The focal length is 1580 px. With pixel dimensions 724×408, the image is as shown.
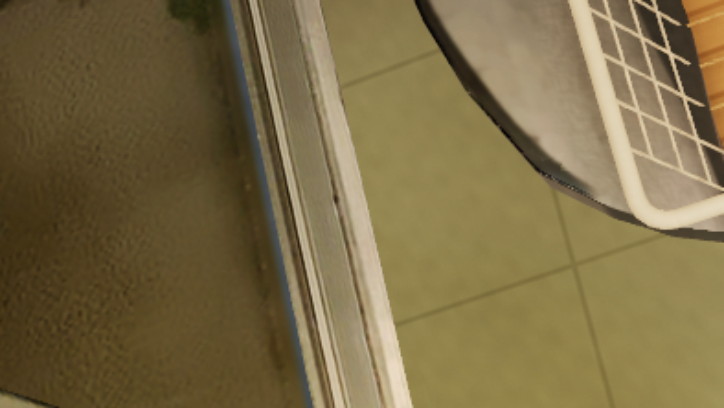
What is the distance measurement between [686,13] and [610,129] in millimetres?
236

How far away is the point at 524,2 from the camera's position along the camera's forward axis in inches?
45.00

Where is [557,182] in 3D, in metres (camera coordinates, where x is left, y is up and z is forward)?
(-0.132, 0.014, 1.061)

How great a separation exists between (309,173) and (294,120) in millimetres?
69

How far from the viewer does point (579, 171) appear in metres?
1.065

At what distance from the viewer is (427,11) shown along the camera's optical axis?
1116mm

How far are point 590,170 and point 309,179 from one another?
33.69 inches

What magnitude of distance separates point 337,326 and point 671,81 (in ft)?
2.404

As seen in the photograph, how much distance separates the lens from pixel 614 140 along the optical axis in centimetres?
101.7

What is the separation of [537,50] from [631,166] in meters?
0.153

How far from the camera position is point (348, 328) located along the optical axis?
6.052 feet

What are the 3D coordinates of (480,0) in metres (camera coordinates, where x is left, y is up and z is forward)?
(-0.085, 0.145, 1.131)

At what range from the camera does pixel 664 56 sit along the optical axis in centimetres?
117.6

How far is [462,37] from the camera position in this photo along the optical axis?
3.646ft

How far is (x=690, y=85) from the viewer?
117.2 cm

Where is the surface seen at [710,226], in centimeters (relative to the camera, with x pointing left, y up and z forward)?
(-25.1, -1.6, 112.9)

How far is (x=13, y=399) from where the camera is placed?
44.55 inches
